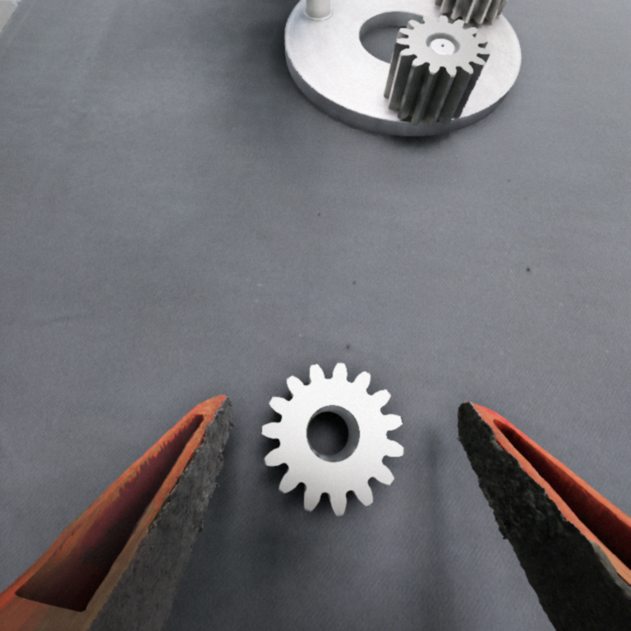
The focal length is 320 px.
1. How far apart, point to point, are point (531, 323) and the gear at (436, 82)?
4.5in
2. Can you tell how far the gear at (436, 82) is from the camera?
5.7in
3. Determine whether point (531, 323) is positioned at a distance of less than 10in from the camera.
yep
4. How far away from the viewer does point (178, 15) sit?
7.9in
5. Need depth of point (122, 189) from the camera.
6.0in
